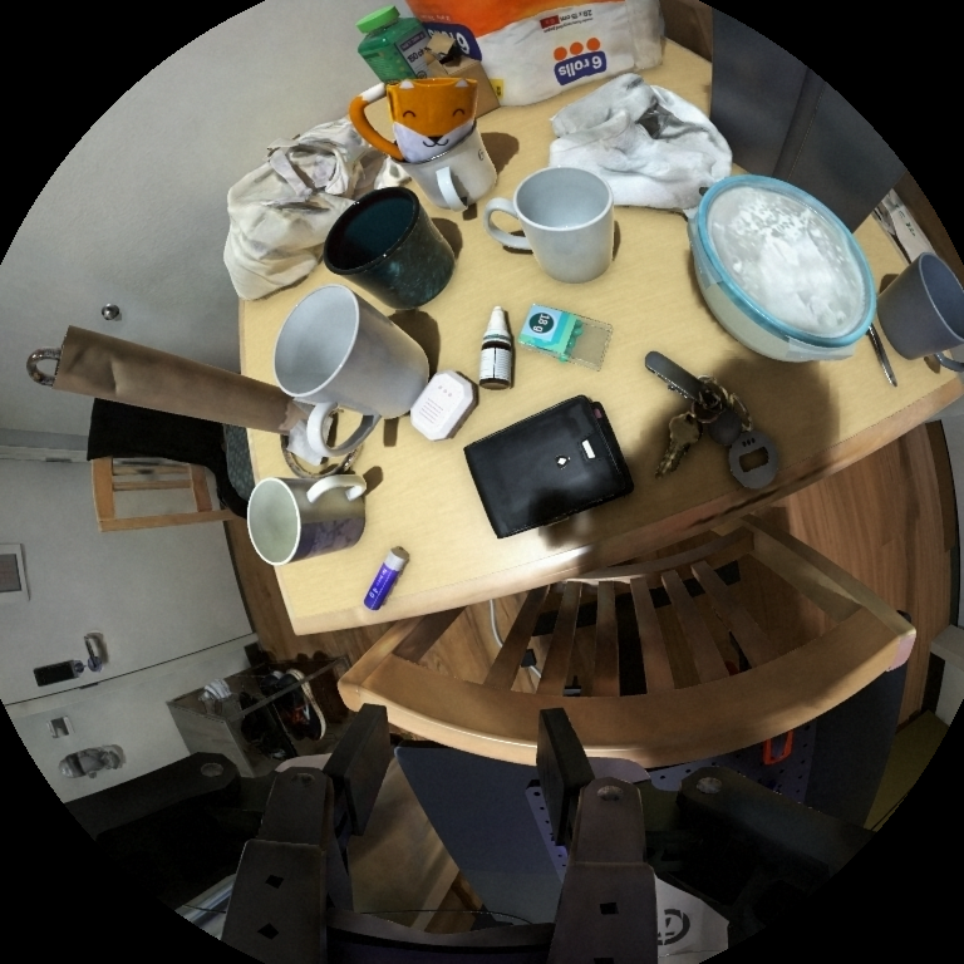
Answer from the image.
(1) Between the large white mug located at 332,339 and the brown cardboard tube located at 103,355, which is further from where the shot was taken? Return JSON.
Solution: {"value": "large white mug"}
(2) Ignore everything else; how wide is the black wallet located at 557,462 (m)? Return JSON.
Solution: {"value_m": 0.118}
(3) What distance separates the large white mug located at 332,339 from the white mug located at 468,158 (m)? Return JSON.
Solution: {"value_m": 0.228}
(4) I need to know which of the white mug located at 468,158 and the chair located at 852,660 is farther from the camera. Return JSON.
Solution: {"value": "white mug"}
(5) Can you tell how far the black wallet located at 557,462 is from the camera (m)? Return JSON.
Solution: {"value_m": 0.264}
